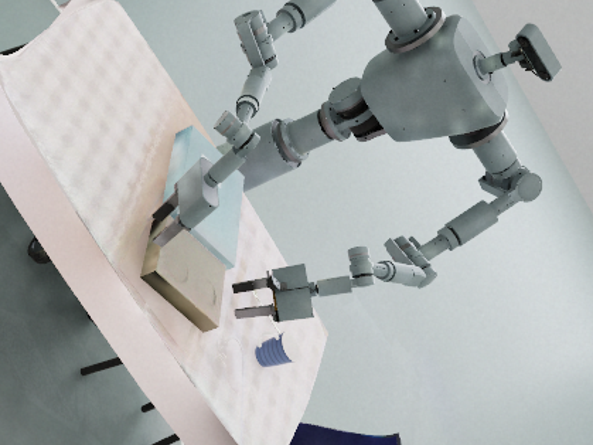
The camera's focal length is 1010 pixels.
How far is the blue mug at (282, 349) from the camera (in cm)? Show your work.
True span: about 11.3 cm
Opposite edges: (254, 349), (298, 349)
Apparent span = 298 - 254 = 44 px
Depth = focal length * true span / apparent span = 1010 * 11.3 / 44 = 259.4 cm
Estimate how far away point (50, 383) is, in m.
3.08
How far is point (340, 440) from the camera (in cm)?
296.5
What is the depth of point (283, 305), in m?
2.40
